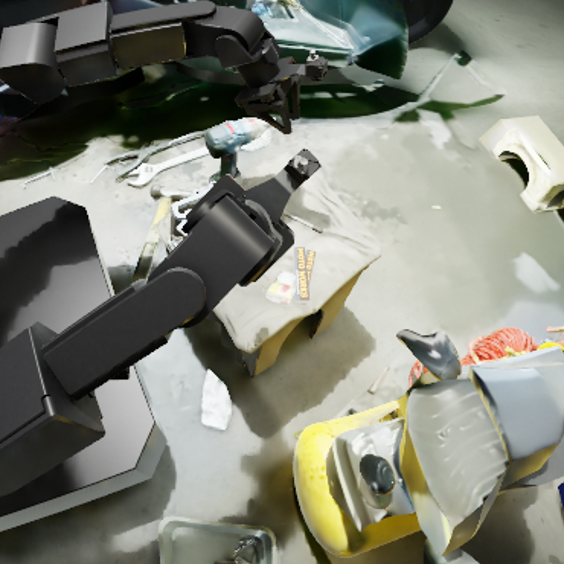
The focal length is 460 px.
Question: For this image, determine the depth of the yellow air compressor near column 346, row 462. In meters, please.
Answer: 0.565

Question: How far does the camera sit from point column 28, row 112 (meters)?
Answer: 1.295

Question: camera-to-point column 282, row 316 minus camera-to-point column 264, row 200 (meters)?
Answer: 0.289

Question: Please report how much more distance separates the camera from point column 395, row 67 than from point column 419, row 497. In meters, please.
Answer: 0.844

